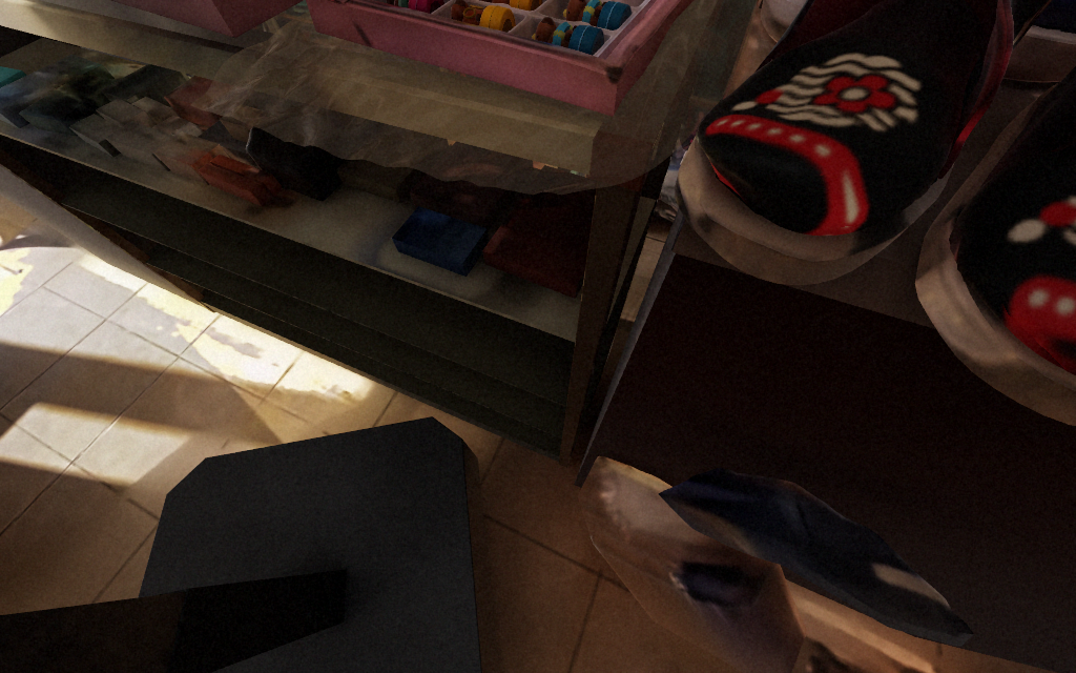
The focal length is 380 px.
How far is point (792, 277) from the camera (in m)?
0.138
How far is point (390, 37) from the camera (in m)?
0.229
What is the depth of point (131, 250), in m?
1.013
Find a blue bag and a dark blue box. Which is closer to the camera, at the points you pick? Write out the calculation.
Blue bag: at (852, 556), depth ≈ 28.4 cm
Dark blue box: at (435, 239), depth ≈ 45.1 cm
Compare the depths: 28.4 < 45.1
Closer to the camera: blue bag
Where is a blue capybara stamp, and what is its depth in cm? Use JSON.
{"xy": [561, 38], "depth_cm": 19.9}
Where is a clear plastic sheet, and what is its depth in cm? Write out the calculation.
Location: (396, 126)
Edge pixels: (200, 110), (723, 94)
Size in the image = √((723 − 200)² + (110 − 94)²) = 523 px
Physical size ≈ 28.7 cm
Depth = focal length × physical size ÷ size in the image = 380 × 28.7 ÷ 523 = 20.9 cm
